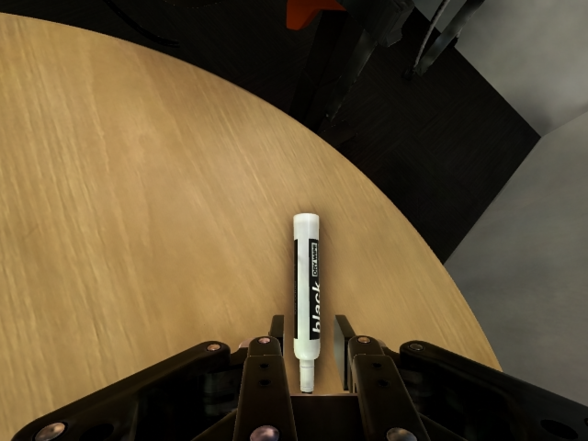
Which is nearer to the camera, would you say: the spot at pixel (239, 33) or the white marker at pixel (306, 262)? That's the white marker at pixel (306, 262).
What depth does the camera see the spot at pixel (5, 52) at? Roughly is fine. It's roughly 7 inches from the lens.
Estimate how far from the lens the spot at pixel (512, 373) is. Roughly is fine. Close to 19 inches.
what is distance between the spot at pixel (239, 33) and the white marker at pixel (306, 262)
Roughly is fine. Around 48 inches, point to point.
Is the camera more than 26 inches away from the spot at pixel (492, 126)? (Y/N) Y
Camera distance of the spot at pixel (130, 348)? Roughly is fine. Close to 6 inches.
